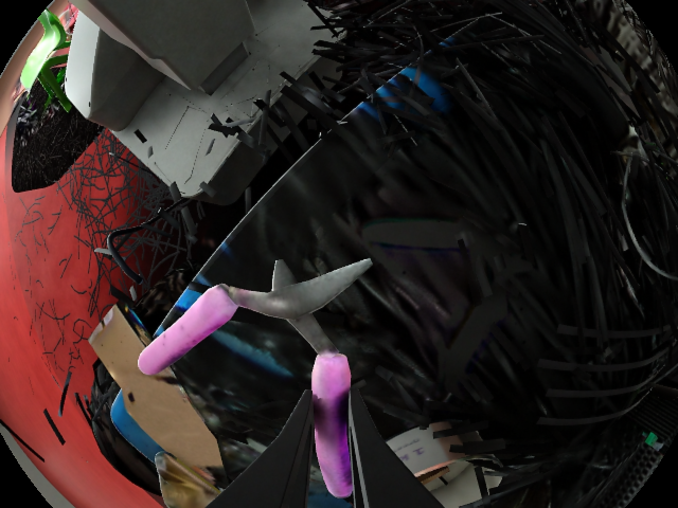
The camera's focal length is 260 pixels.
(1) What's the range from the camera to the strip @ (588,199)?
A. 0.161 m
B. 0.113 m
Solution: A
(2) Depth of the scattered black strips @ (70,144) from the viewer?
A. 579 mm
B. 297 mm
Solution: A
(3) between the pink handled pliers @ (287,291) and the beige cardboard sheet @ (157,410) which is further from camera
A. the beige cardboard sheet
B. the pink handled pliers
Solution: A
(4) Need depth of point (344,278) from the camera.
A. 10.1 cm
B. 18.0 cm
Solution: A
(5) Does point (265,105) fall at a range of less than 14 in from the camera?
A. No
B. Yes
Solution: B
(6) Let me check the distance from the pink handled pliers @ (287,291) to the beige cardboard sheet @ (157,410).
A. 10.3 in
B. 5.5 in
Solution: A
